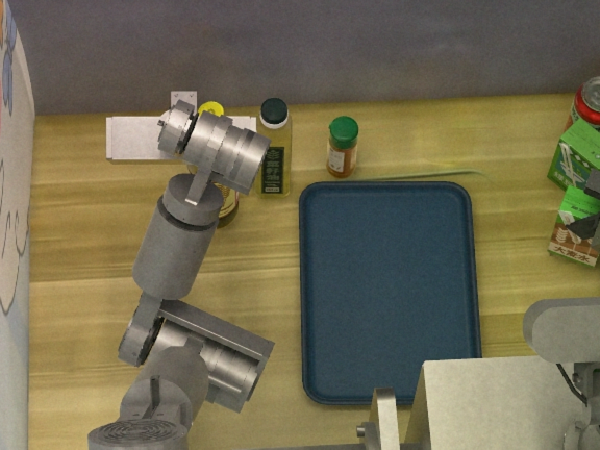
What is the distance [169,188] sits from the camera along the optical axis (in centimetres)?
172.3

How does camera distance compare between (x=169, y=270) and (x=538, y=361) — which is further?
(x=169, y=270)

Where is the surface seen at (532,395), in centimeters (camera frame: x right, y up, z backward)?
(19.1, -14.0, -149.4)

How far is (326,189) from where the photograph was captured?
227.4cm

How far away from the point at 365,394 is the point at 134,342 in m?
0.436

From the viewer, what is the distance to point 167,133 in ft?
5.497

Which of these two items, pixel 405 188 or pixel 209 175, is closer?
pixel 209 175

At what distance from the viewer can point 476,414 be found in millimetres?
1486

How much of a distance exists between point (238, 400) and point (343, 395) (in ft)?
1.199

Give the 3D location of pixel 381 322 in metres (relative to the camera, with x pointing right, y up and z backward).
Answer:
(0.099, -0.118, -2.202)

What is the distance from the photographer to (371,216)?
2265 millimetres

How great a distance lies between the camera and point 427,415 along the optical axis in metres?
1.489

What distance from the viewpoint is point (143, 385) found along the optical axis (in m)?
1.622

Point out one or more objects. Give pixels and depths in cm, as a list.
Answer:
- blue tray [369,286]: 222.2 cm
- spice jar [345,167]: 226.3 cm

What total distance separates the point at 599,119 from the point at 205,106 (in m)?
0.503

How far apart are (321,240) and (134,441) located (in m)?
0.787

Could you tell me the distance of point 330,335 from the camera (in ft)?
7.193

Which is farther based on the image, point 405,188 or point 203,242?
point 405,188
